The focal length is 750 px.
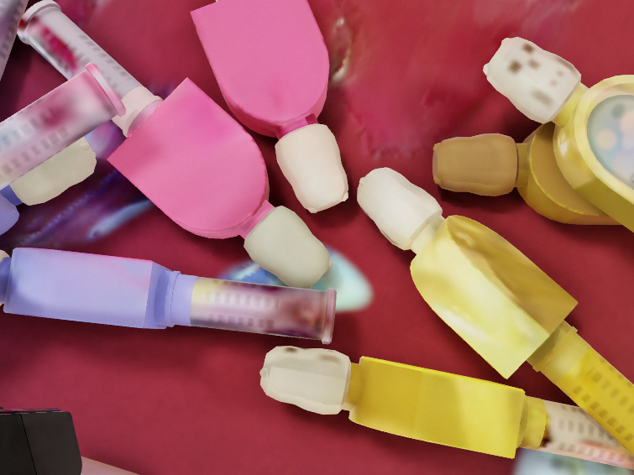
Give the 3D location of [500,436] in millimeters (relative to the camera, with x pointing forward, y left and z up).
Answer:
(283, -70, -75)

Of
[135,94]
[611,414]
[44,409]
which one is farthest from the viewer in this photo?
[135,94]

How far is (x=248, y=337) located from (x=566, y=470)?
0.153 m

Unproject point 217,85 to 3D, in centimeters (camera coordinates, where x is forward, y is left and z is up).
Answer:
(35.0, 4.6, 7.1)

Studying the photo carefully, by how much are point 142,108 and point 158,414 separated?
13.4 cm

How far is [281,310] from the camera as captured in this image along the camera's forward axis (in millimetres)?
302

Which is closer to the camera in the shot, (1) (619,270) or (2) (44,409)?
(2) (44,409)

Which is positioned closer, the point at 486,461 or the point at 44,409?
the point at 44,409

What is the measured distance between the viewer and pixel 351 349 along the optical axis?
336mm

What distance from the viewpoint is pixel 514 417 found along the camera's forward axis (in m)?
0.284

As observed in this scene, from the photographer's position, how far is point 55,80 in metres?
0.348

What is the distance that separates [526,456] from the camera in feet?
1.087

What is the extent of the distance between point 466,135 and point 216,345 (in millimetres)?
150

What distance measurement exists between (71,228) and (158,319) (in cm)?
6.9

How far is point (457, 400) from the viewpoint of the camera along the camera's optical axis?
285mm

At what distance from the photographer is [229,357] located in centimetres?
33.4

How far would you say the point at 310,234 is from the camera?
0.324 metres

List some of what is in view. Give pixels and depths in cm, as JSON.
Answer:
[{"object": "yellow toy", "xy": [361, 394], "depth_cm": 29.9}, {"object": "pink toy", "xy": [255, 48], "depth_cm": 32.5}]
